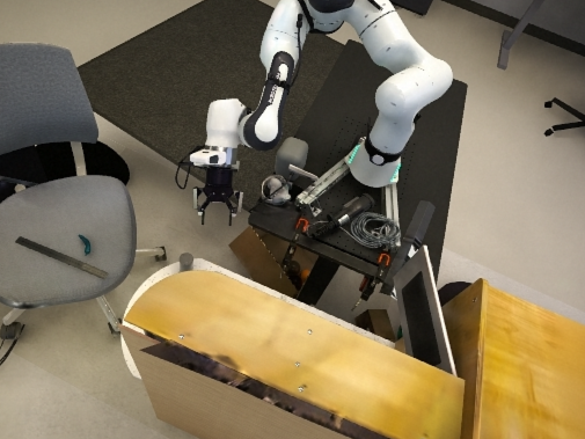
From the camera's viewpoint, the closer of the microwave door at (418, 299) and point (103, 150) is the microwave door at (418, 299).
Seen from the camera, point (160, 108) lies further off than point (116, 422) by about 0.93 meters.
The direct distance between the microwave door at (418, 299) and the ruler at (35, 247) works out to 1.17 meters.
